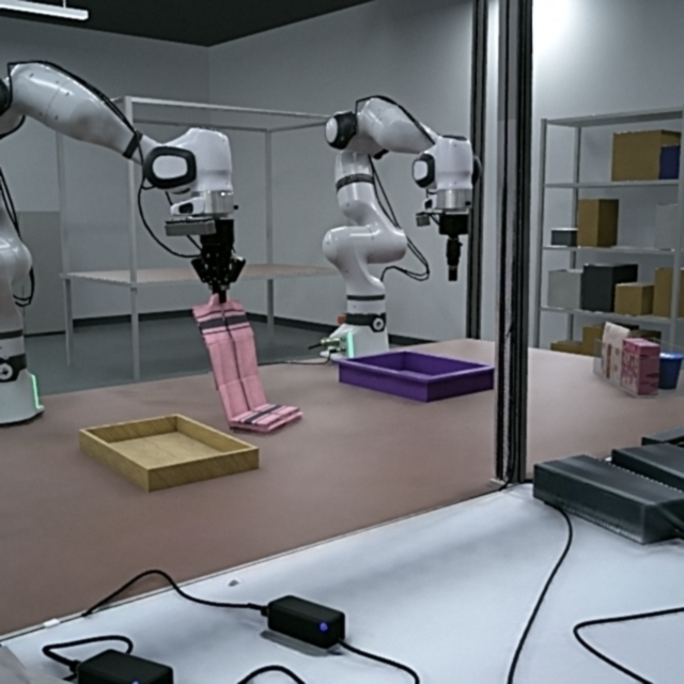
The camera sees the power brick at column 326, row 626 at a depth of 2.9 ft.
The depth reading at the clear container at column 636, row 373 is 6.8 ft.
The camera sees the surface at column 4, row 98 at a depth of 5.5 ft.
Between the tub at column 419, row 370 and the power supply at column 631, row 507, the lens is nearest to the power supply.
